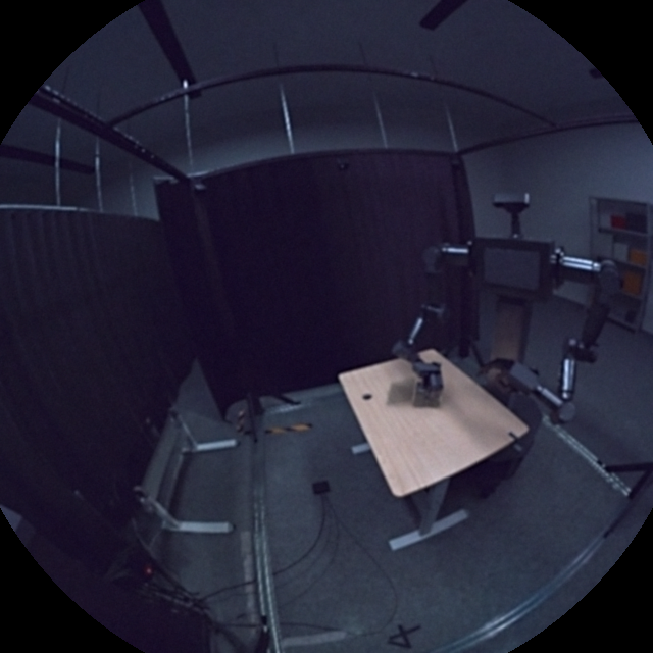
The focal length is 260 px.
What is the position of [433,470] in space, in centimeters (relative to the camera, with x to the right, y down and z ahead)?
(35.5, 48.0, 71.3)

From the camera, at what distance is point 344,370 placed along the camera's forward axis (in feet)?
7.871

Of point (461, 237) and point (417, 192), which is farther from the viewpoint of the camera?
point (417, 192)

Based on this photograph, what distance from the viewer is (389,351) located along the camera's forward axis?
2.428 metres

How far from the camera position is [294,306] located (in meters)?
2.164

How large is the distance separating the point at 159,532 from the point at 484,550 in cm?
183.6

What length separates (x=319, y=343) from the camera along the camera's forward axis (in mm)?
2289

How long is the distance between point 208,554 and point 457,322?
2958 millimetres

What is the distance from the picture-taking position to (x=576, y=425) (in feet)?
3.757

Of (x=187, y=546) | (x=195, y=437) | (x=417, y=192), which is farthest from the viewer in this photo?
(x=417, y=192)

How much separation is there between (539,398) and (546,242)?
0.527m

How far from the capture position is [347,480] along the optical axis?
4.523ft

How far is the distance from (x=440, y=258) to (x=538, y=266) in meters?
0.474

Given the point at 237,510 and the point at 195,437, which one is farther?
the point at 195,437

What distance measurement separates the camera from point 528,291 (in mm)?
745

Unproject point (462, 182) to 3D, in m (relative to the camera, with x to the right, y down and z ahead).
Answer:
(1.147, -1.216, 1.720)

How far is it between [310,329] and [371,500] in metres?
1.467

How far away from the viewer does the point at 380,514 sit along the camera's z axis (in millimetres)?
1111

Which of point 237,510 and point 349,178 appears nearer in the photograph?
point 237,510

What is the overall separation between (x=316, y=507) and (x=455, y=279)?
2.411 m

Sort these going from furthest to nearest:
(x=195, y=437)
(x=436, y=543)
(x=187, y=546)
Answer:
(x=195, y=437)
(x=187, y=546)
(x=436, y=543)

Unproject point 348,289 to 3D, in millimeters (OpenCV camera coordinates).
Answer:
(192, -326, 2231)

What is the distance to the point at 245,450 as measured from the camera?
5.640 ft
